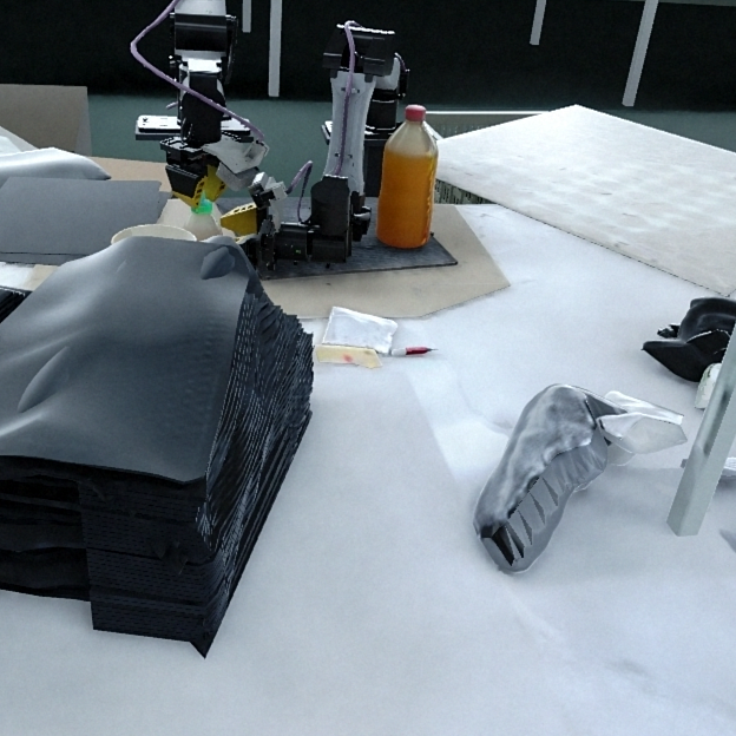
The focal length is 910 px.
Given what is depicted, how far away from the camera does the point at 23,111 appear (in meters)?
2.449

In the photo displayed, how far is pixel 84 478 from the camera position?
0.681 m

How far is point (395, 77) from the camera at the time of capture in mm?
1594

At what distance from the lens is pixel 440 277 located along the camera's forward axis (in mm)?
1404

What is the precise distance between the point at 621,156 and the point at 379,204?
2.640 ft

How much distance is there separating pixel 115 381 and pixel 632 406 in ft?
1.728

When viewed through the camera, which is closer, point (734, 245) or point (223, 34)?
point (223, 34)

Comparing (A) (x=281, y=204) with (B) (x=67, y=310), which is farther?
(A) (x=281, y=204)

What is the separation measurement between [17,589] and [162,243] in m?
0.389

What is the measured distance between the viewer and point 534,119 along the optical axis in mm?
2209

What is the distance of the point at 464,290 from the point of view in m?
1.372

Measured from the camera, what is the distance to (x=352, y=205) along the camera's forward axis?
136.3cm

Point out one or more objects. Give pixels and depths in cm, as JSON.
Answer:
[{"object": "white packet", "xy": [341, 342], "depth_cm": 120.7}, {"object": "beige board", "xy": [422, 295], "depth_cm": 134.7}, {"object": "grey plastic bag", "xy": [541, 472], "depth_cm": 89.1}, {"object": "white mat", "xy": [639, 207], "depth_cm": 174.9}]

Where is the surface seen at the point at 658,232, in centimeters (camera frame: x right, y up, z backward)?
(52.7, 24.5, -164.2)

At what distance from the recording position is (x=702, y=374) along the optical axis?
1.183 meters

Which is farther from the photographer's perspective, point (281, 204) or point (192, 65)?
point (281, 204)

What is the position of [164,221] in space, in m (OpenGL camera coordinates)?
(-0.337, 0.243, -1.499)

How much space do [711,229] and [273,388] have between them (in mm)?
1096
